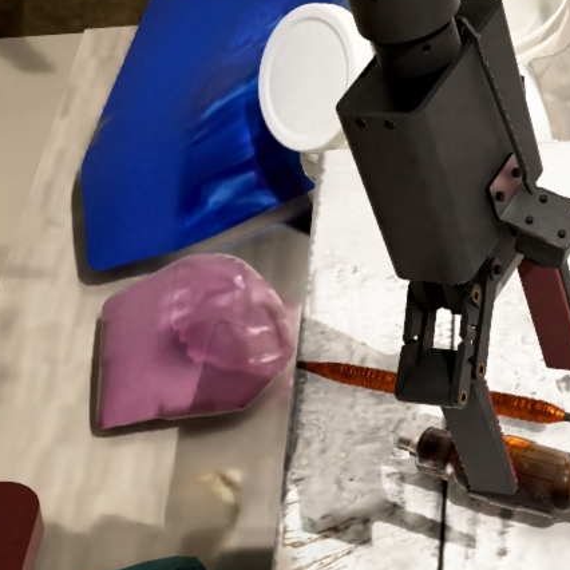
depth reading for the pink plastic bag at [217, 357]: 1.79 m
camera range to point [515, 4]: 2.12 m
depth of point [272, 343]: 1.81 m
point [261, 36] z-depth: 2.07 m
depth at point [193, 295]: 1.83 m
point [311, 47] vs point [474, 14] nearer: point [474, 14]
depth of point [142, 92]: 2.08 m
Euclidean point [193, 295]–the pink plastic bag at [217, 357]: 0.06 m
